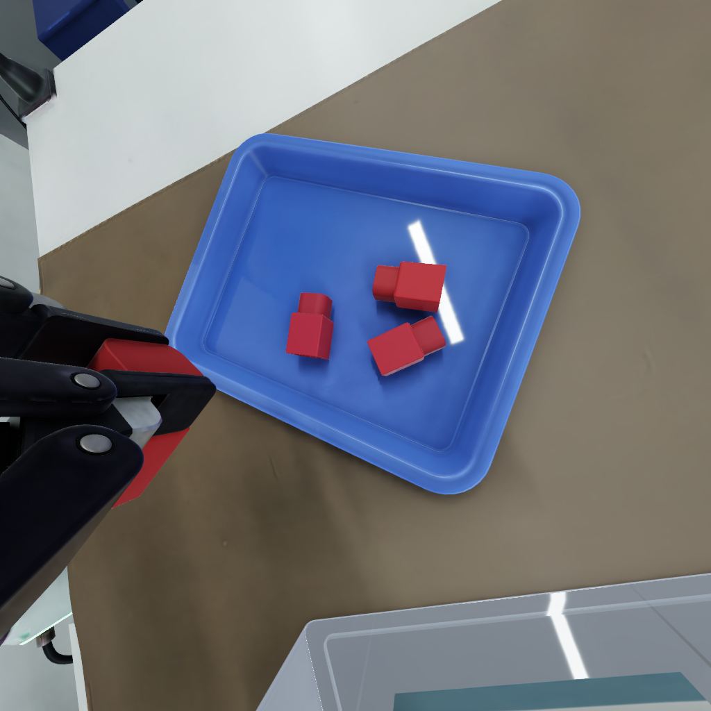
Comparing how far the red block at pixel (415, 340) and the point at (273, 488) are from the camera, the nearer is the red block at pixel (415, 340).
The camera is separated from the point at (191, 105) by 0.348 metres.
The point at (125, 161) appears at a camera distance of 0.369 metres.
